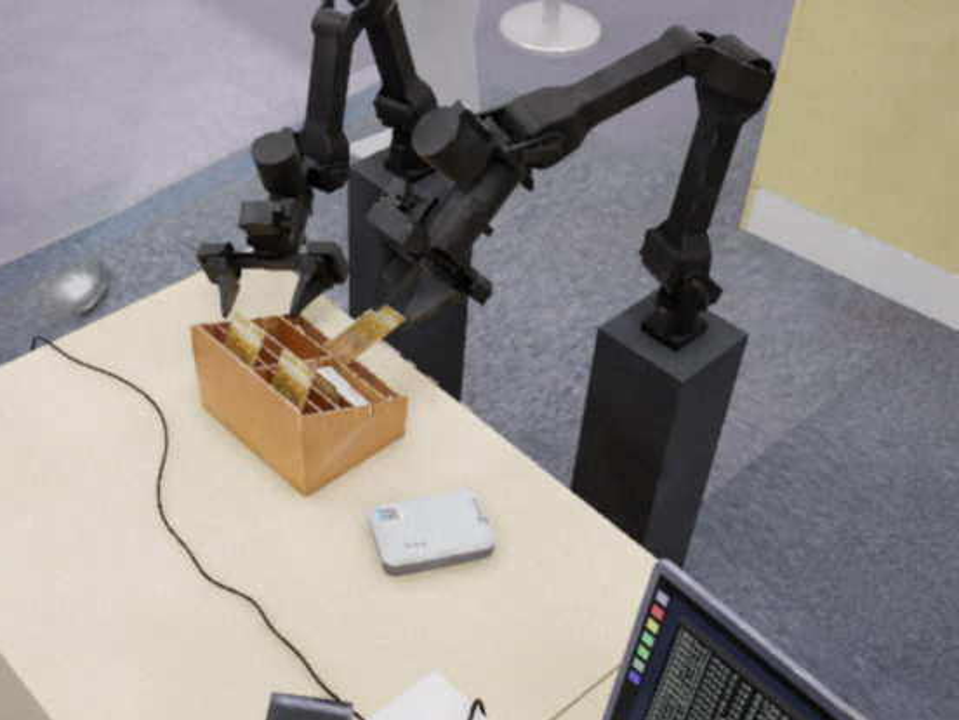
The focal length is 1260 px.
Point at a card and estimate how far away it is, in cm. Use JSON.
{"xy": [346, 345], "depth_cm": 137.8}
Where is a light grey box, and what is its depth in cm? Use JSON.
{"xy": [409, 548], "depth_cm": 134.4}
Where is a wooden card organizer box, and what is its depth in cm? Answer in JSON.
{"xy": [374, 428], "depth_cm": 144.6}
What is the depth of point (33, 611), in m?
1.308
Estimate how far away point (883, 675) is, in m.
2.147
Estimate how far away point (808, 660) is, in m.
2.167
